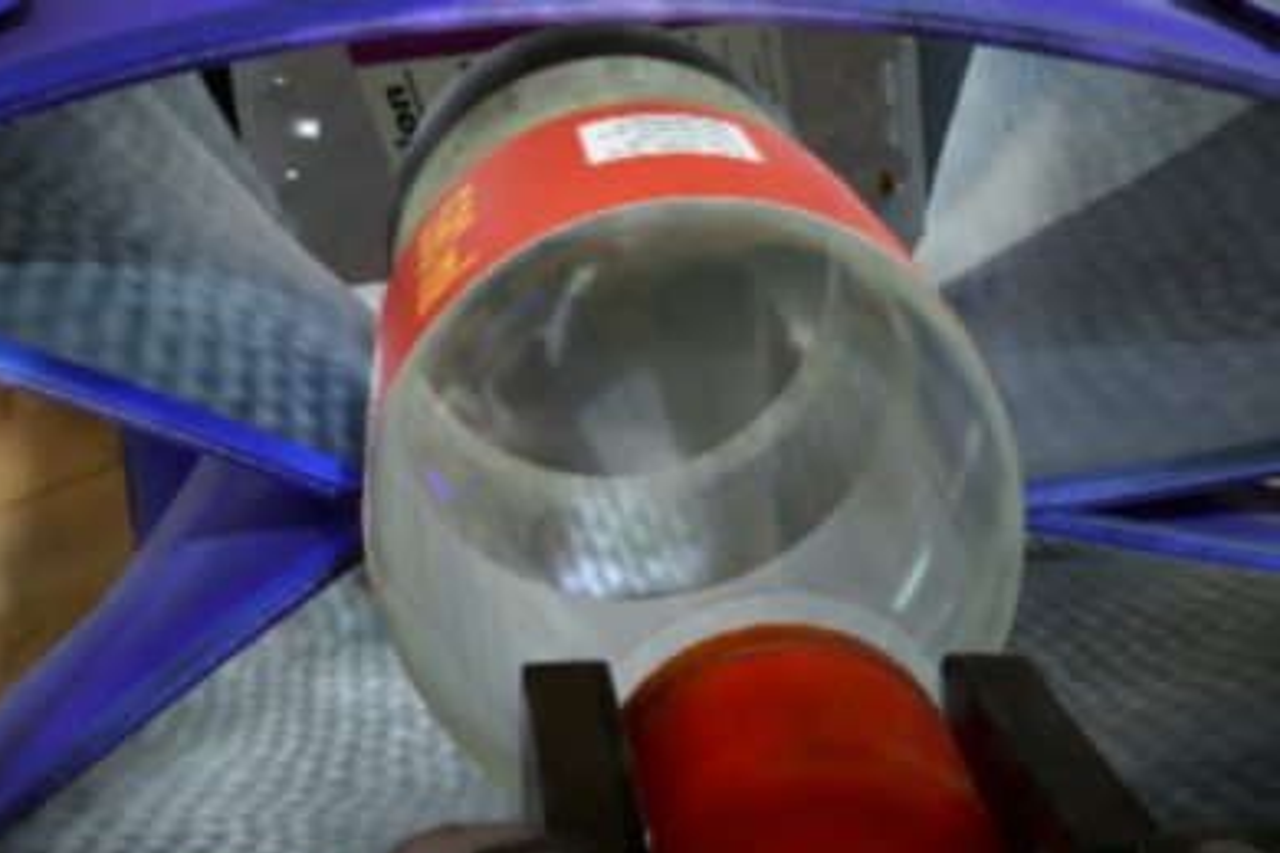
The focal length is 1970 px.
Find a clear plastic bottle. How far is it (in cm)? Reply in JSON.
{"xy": [559, 444], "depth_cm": 18.3}
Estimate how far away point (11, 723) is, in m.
0.33
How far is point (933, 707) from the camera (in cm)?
15.8
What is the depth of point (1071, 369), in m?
0.35
